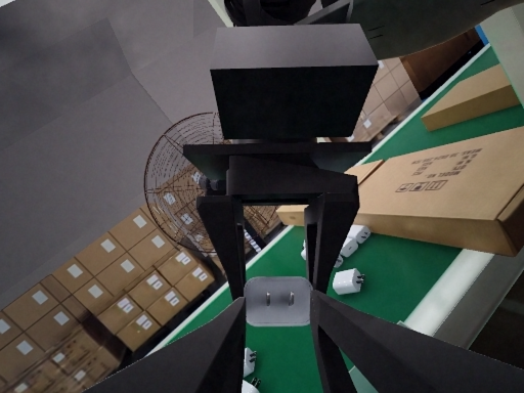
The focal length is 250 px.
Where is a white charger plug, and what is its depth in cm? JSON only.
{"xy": [347, 284], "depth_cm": 45.0}
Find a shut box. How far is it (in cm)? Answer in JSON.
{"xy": [471, 96], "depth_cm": 71.6}
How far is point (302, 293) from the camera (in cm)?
14.5
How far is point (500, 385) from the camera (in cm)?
3.3
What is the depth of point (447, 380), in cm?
3.4
